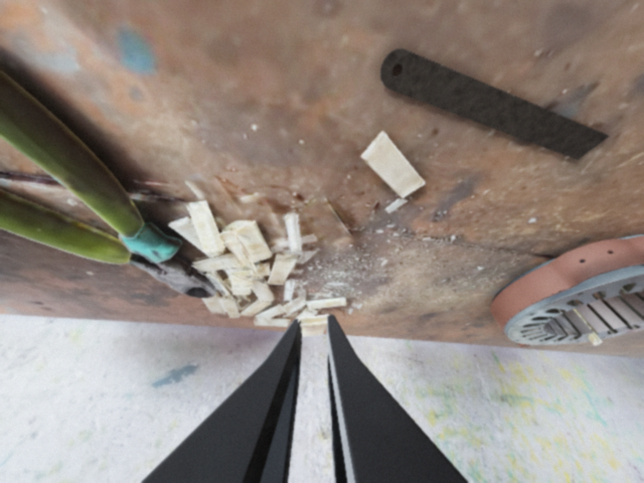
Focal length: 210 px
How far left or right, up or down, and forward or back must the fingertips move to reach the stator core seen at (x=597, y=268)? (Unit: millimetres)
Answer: 188 right, 5 up and 45 forward
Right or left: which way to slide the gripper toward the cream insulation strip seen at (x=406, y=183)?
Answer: right
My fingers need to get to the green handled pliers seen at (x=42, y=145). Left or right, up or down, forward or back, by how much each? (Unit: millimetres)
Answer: 108 left, 79 up and 17 forward
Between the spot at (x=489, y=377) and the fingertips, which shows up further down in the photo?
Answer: the spot at (x=489, y=377)
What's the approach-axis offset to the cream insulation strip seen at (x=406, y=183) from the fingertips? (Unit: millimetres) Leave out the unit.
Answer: 41
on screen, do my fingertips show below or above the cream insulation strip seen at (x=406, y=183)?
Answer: below
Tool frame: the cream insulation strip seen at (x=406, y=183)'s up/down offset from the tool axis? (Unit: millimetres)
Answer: 61 up
